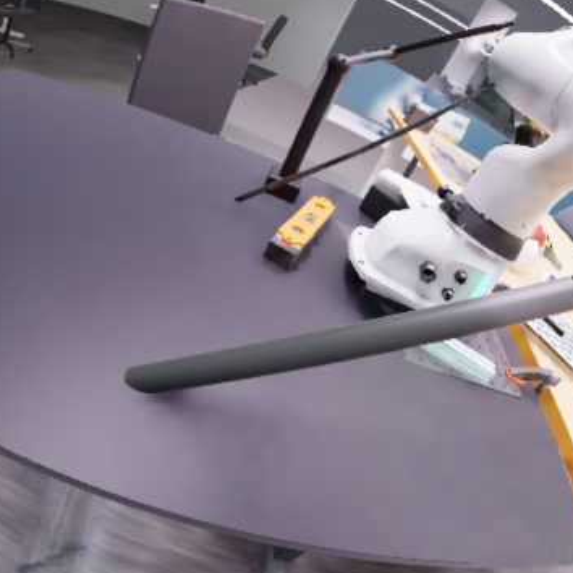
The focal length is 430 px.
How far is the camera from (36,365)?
31.4 cm

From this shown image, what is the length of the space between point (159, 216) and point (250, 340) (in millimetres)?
222

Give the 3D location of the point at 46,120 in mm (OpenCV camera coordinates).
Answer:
(-413, -281, 624)

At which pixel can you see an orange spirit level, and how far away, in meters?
(288, 233), 0.574 meters

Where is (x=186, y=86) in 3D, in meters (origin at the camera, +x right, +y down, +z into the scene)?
(-0.354, -0.690, 1.369)

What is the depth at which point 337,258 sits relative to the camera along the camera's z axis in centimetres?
64.6

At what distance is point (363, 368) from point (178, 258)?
24.7 cm

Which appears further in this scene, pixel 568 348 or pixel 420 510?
pixel 568 348

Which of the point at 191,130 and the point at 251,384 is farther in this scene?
the point at 191,130

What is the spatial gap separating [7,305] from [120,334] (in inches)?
4.49

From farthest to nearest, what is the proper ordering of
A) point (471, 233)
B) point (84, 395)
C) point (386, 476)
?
point (471, 233)
point (386, 476)
point (84, 395)

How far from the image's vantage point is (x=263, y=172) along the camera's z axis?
783 millimetres

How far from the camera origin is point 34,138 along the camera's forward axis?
1.868ft

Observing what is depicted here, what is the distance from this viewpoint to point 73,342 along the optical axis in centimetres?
34.8

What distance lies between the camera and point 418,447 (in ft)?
1.349

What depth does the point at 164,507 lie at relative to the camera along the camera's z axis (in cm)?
27.3

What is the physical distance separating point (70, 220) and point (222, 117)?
49.31 inches

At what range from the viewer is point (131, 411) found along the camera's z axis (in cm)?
32.3
